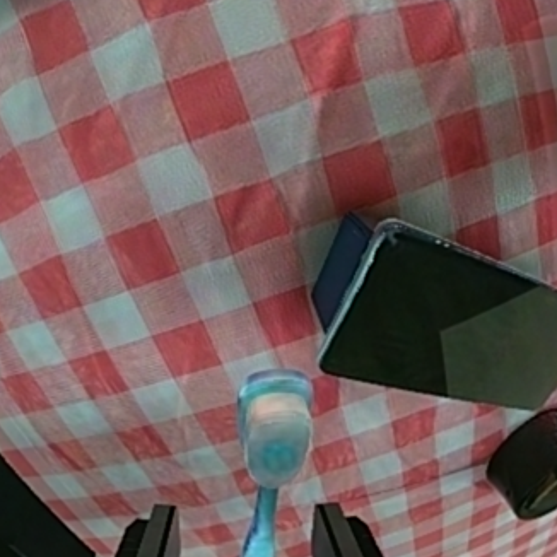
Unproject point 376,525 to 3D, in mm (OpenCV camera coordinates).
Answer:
(92, 221, 335)

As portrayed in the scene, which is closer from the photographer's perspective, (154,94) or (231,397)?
(154,94)

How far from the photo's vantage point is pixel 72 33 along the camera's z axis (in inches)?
6.46

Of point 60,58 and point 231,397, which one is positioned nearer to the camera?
point 60,58

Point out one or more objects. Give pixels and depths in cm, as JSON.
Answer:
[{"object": "black smartphone", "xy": [482, 354], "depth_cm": 19.8}, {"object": "black bottle lid", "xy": [551, 451], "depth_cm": 27.1}, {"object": "light blue toothbrush", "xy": [265, 410], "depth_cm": 7.9}, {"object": "dark blue box", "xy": [335, 286], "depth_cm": 20.0}]

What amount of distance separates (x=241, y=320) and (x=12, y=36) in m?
0.196

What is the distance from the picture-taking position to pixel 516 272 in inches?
7.19

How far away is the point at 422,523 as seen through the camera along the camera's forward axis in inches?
13.57

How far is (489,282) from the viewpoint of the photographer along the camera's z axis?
0.597ft

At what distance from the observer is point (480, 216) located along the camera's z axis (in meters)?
0.225

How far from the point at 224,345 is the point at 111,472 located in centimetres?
14.5

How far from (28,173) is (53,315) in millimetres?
83

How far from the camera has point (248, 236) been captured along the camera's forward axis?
216 mm

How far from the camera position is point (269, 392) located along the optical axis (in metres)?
0.086

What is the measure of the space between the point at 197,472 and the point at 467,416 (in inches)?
7.87

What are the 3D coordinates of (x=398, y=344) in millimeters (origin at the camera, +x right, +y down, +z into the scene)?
(55, 30, 189)

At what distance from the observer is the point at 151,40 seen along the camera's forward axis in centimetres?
17.1

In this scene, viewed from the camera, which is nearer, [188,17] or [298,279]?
[188,17]
